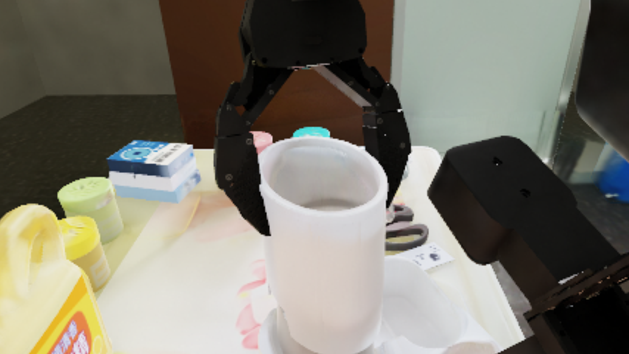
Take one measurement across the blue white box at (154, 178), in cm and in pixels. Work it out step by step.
True size ≈ 11.4 cm
Edges: (118, 185), (191, 173)
Apparent size = √((191 - 118)² + (185 - 173)²) = 74 px
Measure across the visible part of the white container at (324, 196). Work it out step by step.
True size ≈ 9.3 cm
Edges: (263, 249), (384, 243)
Apparent size = √((384 - 263)² + (249 - 243)²) = 121 px
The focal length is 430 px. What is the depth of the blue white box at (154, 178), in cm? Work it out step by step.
Distance from the camera = focal length × true size / apparent size = 430 × 11.4 / 74 = 66.2 cm
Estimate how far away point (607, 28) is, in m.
0.378
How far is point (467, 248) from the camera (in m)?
0.193
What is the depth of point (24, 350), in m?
0.313
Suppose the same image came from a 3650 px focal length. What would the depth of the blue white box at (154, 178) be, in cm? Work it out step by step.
Distance from the camera = focal length × true size / apparent size = 3650 × 11.4 / 74 = 562.3 cm
